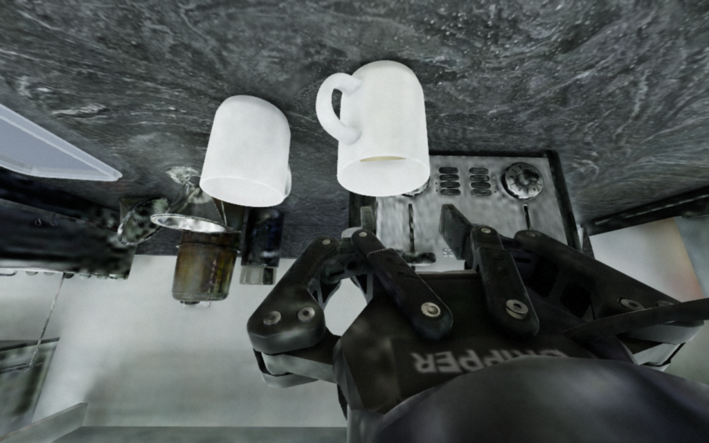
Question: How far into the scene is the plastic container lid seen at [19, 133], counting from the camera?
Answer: Approximately 298mm.

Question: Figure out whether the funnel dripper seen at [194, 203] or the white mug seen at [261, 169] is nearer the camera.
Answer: The white mug.

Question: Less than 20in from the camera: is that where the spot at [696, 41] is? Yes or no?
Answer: Yes.

